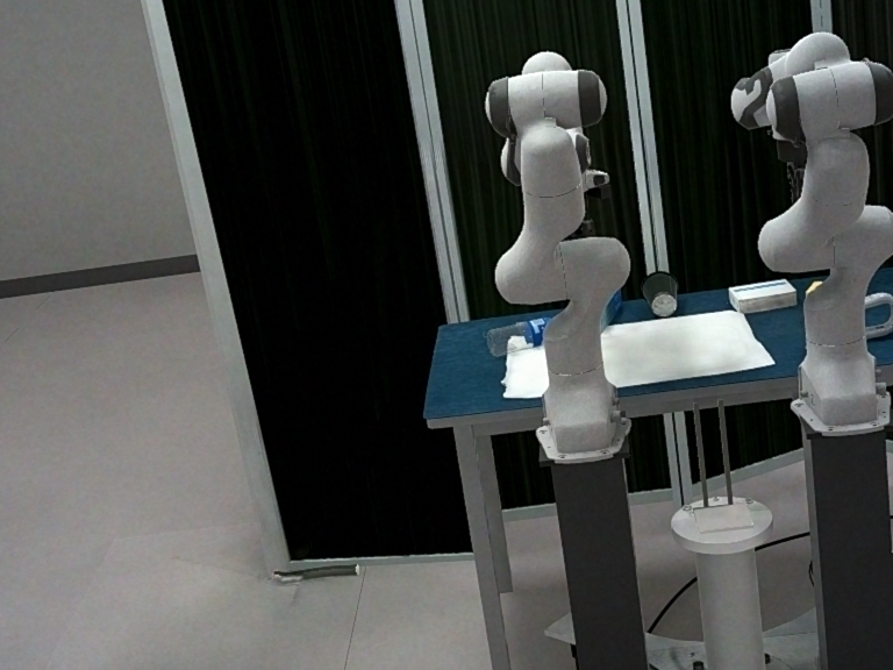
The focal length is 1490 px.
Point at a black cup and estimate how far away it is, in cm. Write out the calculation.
Position in the image: (662, 293)
Edge pixels: (659, 273), (659, 316)
Size in pixels = 316 - 273 = 43 px
Physical size: about 10.5 cm
Distance = focal length * physical size / size in pixels = 1490 * 10.5 / 43 = 363.8 cm
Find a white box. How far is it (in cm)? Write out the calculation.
Position in the image: (771, 299)
Edge pixels: (730, 301), (796, 291)
Size in pixels = sqrt((796 - 730)^2 + (301 - 291)^2) = 67 px
Physical size: about 15.5 cm
Distance = focal length * physical size / size in pixels = 1490 * 15.5 / 67 = 344.7 cm
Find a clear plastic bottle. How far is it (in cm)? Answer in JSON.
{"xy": [515, 336], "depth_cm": 341.1}
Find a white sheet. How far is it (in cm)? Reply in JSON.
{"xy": [649, 364], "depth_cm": 323.4}
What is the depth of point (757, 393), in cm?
315.5
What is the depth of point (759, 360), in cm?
317.3
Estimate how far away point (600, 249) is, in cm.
280.6
